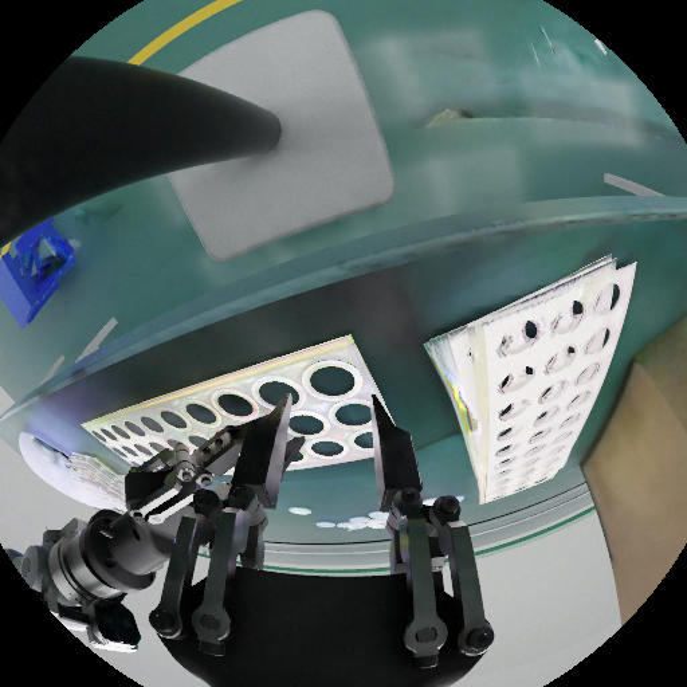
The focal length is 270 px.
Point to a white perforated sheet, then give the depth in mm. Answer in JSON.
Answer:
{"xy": [546, 338], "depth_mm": 124}

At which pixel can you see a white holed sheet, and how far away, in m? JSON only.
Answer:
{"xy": [195, 393], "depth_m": 0.161}

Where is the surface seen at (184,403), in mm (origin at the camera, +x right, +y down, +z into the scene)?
(-113, 42, 168)

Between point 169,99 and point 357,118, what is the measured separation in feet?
1.654

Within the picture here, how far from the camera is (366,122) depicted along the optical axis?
49.1 cm

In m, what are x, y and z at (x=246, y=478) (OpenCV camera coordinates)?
(-0.035, 0.048, 0.086)

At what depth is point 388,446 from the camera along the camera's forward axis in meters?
0.100

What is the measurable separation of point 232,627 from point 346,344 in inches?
4.80

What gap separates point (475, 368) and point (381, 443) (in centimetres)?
7.2

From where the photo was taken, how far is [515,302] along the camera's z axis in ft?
0.384

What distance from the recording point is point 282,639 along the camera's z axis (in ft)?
0.125

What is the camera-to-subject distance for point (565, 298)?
0.108m

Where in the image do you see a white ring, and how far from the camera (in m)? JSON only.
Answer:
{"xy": [352, 392], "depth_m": 0.155}

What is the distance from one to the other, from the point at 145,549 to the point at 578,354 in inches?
12.52

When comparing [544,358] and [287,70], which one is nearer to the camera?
[544,358]

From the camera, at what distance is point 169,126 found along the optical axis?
152 millimetres

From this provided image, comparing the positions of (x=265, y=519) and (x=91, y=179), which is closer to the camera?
(x=265, y=519)

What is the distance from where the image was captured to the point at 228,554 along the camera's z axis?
54 millimetres

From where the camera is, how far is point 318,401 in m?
0.162

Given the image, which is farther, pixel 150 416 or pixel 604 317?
pixel 150 416
